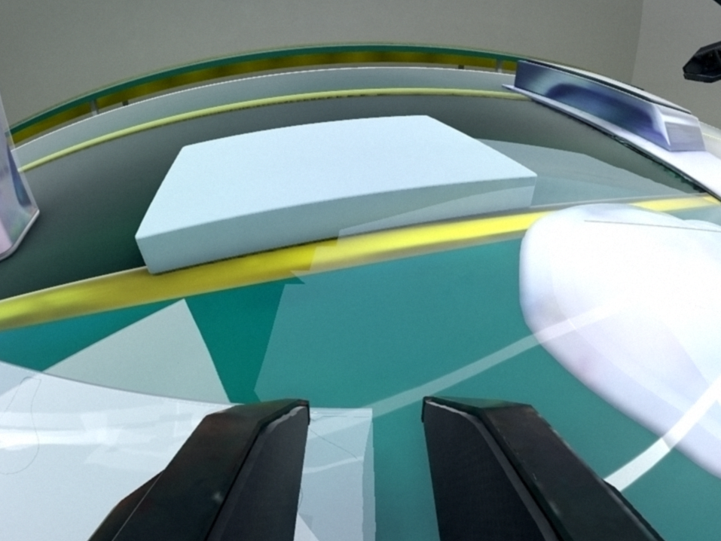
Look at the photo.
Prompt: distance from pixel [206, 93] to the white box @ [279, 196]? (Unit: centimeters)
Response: Around 55.3 centimeters, point to point.

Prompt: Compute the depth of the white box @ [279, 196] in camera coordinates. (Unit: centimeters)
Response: The white box @ [279, 196] sits about 14.5 centimeters away.

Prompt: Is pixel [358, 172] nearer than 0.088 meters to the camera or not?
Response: no

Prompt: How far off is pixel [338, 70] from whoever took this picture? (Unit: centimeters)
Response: Close to 67.4 centimeters.

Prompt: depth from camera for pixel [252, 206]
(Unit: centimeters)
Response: About 13.8 centimeters.

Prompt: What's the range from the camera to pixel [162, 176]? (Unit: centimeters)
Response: It's about 23.7 centimeters away.

